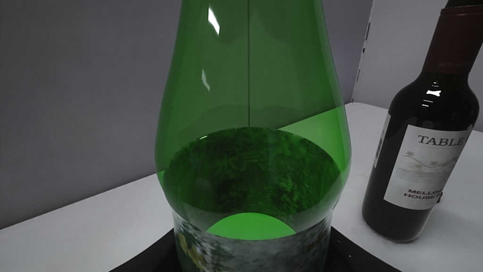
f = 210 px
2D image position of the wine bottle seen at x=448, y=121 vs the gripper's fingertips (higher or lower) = higher
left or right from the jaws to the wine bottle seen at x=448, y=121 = right
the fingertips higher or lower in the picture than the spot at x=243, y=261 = higher
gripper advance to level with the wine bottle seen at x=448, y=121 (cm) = 6.6
